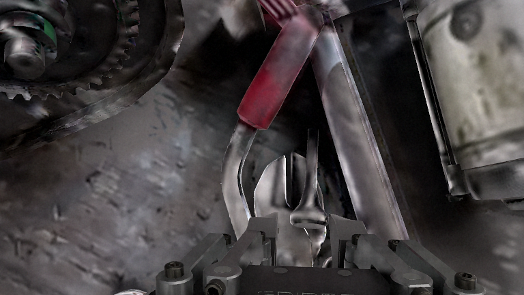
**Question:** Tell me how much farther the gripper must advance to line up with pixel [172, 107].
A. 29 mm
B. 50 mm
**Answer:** B

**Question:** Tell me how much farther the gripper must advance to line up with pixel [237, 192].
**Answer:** 11 mm

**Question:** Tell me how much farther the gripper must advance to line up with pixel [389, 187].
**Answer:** 10 mm

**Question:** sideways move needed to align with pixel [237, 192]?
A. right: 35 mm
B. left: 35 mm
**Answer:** B

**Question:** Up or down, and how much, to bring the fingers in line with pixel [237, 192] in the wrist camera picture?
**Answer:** Up: 11 mm

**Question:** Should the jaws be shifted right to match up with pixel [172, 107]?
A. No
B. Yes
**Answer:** A

